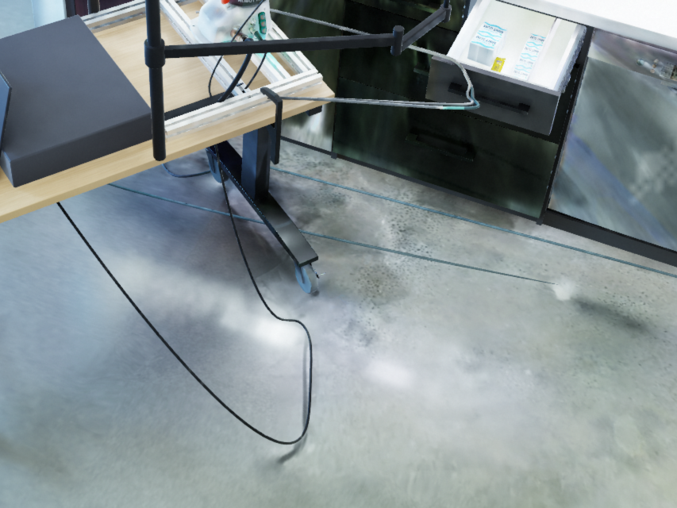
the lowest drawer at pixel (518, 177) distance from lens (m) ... 4.1
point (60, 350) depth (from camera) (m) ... 3.8
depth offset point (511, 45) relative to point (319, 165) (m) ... -0.6
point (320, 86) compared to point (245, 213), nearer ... point (320, 86)
